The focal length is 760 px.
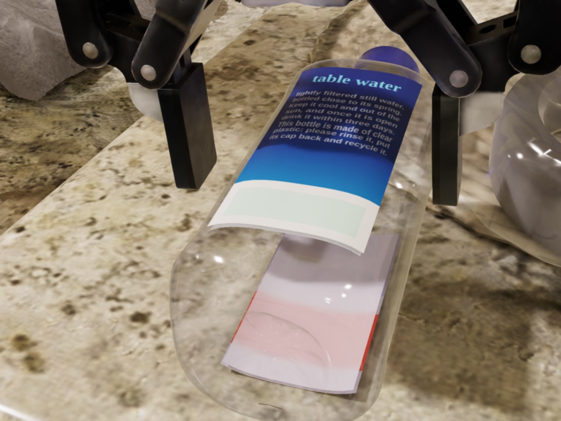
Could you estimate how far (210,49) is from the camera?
0.727 m

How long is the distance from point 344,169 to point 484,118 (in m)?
0.042

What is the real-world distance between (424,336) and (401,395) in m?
0.027

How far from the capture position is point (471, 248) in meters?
0.291

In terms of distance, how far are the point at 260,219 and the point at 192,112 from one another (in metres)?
0.057

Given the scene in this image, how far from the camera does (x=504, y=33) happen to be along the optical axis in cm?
20.0

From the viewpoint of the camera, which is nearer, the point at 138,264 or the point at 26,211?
the point at 138,264

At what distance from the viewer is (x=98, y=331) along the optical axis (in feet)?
0.845

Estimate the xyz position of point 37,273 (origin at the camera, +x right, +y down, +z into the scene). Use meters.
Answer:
(-0.090, 0.023, 0.283)

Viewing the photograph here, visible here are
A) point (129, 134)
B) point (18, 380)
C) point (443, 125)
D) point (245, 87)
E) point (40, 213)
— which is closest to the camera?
point (443, 125)

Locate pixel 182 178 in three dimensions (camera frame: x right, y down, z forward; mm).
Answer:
(-32, -11, 252)

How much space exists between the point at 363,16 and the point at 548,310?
26.2 cm

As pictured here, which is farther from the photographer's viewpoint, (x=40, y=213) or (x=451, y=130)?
(x=40, y=213)

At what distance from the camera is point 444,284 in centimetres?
27.5

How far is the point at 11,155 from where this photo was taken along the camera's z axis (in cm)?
57.5

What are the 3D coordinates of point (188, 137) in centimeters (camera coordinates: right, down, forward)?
(-2.9, -2.3, 24.3)

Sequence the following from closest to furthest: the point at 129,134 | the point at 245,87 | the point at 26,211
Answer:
the point at 129,134, the point at 245,87, the point at 26,211

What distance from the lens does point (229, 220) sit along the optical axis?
0.678 ft

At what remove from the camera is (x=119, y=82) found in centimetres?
67.3

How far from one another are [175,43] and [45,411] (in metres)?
0.117

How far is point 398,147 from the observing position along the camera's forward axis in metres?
0.240

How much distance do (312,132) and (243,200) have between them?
0.135 feet

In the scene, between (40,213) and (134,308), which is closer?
(134,308)
